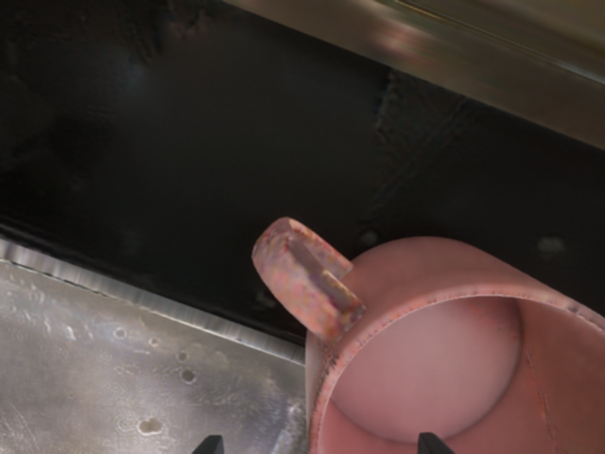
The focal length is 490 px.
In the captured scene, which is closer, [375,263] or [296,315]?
[296,315]

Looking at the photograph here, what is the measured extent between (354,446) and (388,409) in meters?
0.02

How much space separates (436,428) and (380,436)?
2.0 centimetres

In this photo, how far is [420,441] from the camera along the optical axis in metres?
0.10

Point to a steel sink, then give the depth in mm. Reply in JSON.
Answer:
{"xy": [133, 295], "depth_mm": 169}

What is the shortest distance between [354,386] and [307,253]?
0.256 feet

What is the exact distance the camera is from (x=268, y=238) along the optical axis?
0.12 meters

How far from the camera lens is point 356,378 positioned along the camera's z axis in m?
0.17

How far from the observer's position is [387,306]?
0.344ft

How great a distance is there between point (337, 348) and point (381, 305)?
0.01m

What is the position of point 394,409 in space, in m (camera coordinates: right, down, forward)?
(0.032, 0.063, 0.170)

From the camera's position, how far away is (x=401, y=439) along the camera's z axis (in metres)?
0.17

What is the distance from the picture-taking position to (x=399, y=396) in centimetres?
16.9

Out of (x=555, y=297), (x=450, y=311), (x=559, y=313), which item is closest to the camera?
(x=555, y=297)

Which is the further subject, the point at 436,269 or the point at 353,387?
the point at 353,387

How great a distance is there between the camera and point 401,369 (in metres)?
0.17

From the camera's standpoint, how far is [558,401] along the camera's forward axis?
0.14 meters

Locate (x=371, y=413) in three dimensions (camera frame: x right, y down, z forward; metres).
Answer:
(0.024, 0.064, 0.170)
